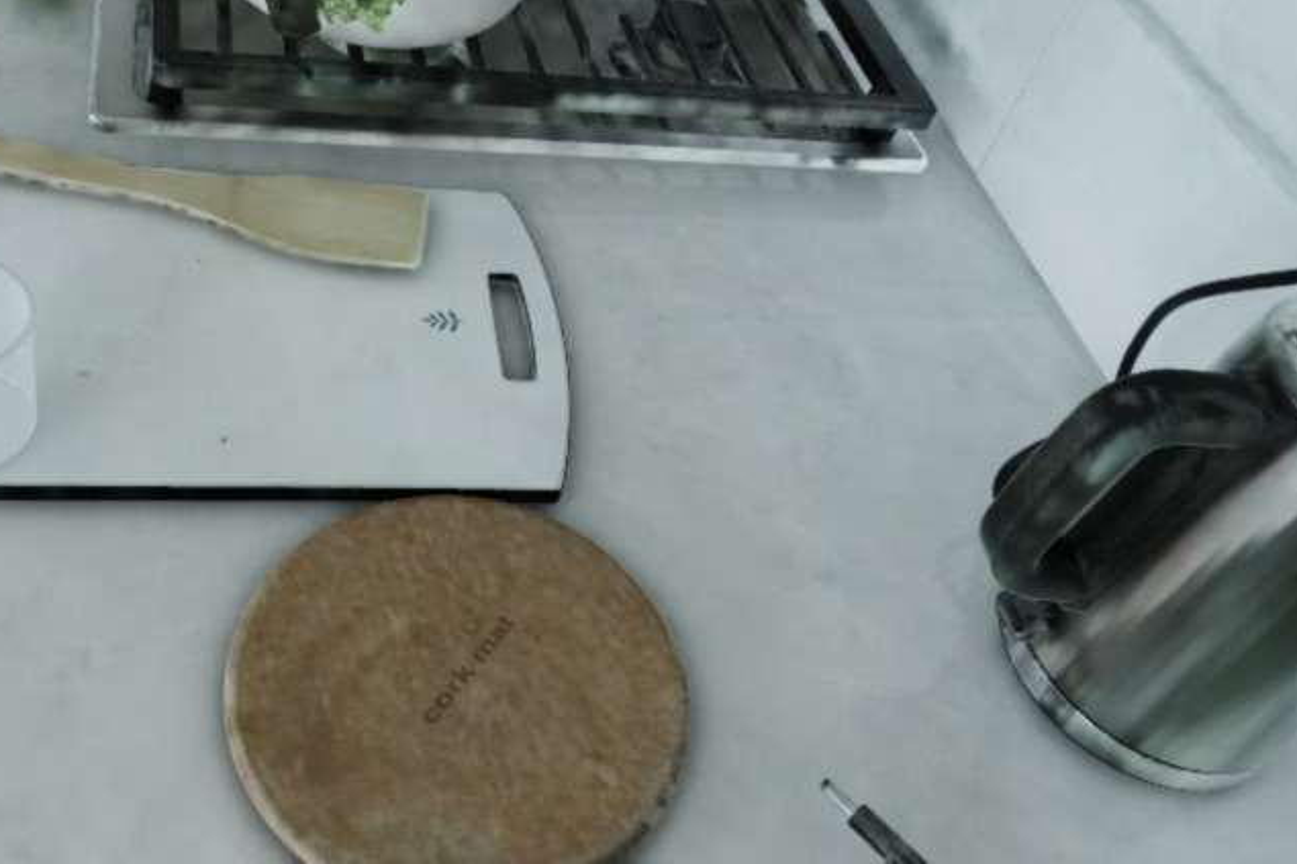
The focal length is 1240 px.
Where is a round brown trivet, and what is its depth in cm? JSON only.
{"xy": [415, 717], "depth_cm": 47.2}
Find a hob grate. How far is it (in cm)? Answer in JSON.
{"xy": [333, 76], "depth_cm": 67.5}
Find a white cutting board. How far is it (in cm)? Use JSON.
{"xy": [162, 370], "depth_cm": 55.9}
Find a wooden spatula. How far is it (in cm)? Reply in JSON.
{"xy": [378, 215], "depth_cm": 65.0}
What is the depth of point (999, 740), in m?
0.537
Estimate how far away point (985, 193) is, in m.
0.828
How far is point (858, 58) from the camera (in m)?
0.839
